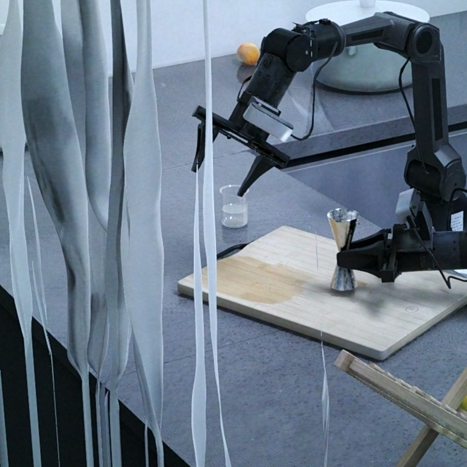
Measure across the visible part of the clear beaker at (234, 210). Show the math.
Real size ~ 7.3 cm
Opposite edges: (234, 184), (234, 227)
Apparent size = 227 - 184 = 43 px
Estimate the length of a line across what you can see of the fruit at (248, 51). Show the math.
Real size ~ 5.0 cm
Opposite edges: (248, 42), (248, 65)
Apparent size = 65 - 42 = 23 px
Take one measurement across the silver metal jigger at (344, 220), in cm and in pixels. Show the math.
Real size ~ 5.2 cm
Opposite edges: (341, 208), (351, 241)
Apparent size = sqrt((351 - 341)**2 + (241 - 208)**2) = 34 px
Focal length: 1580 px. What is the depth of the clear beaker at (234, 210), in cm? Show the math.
Distance from the camera = focal length * real size / apparent size = 1580 * 7.3 / 43 = 268.2 cm
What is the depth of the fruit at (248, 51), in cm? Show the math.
Distance from the camera = focal length * real size / apparent size = 1580 * 5.0 / 23 = 343.5 cm
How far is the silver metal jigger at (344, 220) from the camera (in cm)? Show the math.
Distance from the camera = focal length * real size / apparent size = 1580 * 5.2 / 34 = 241.6 cm
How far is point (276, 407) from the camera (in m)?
2.08
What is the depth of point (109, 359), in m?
2.22
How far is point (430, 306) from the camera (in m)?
2.31
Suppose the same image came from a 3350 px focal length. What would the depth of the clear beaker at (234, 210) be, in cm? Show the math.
Distance from the camera = focal length * real size / apparent size = 3350 * 7.3 / 43 = 568.7 cm
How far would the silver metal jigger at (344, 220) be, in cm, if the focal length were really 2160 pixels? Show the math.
Distance from the camera = focal length * real size / apparent size = 2160 * 5.2 / 34 = 330.4 cm
